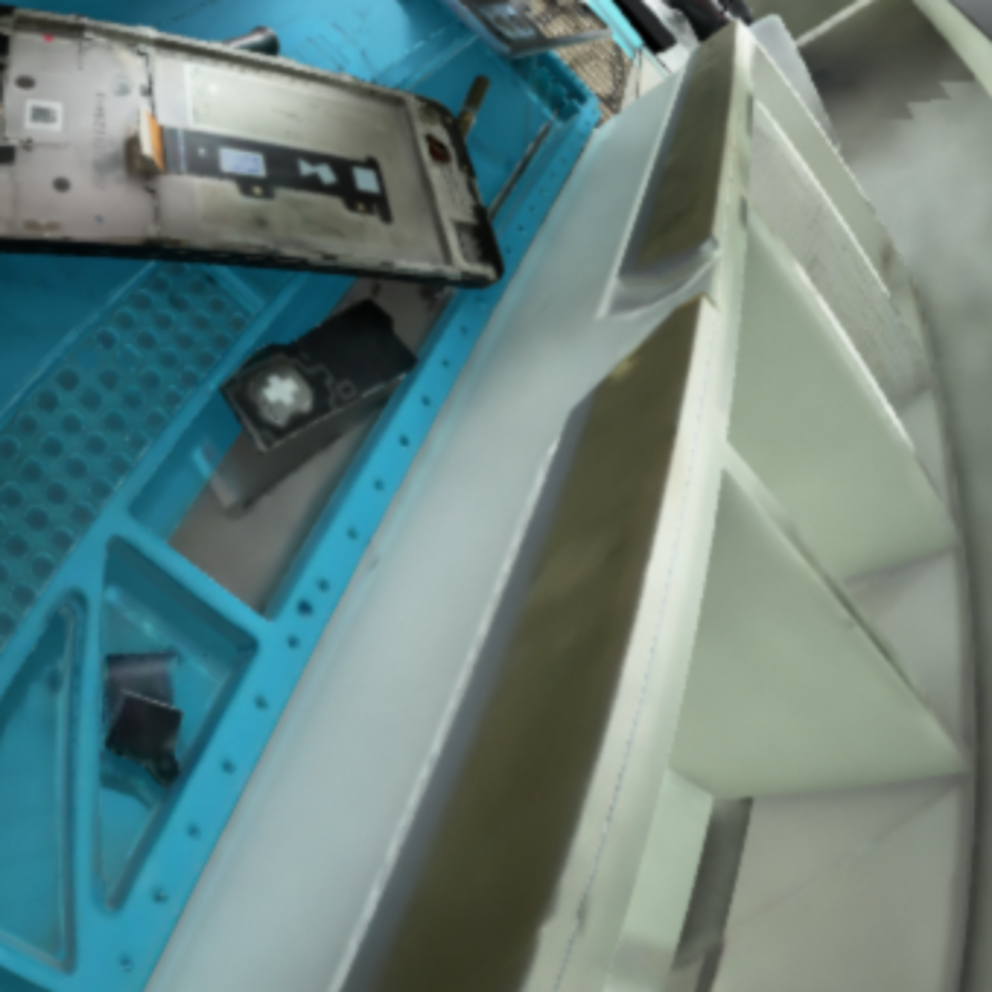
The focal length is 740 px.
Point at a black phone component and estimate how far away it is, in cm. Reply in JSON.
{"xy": [304, 372], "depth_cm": 17.3}
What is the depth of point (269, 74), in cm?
19.2
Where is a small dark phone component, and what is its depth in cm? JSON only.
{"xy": [161, 678], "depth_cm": 13.3}
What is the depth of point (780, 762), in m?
0.189
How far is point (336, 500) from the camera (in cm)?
17.2
